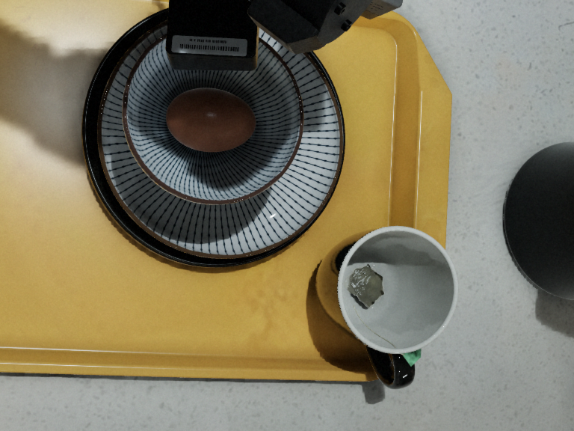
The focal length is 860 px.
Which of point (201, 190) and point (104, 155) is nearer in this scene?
point (201, 190)

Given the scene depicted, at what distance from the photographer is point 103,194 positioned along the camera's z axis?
628 mm

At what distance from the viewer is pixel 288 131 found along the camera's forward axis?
0.57 metres

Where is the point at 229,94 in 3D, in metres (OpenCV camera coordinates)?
(-0.038, -0.080, 0.570)

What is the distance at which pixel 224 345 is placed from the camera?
0.67 meters

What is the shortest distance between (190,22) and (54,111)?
20.8 centimetres

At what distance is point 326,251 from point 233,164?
13.6 cm

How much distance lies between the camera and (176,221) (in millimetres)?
634

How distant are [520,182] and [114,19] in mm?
354

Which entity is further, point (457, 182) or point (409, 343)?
point (457, 182)

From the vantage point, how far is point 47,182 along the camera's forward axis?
2.088 feet

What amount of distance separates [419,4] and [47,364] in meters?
0.41

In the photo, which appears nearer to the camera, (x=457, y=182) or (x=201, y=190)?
(x=201, y=190)

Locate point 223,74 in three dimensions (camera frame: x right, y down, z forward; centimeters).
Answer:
(-4.3, -9.7, 59.3)

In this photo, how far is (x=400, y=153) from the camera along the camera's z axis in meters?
0.70

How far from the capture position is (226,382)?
2.192 feet

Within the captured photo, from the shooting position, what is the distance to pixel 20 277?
2.061 ft
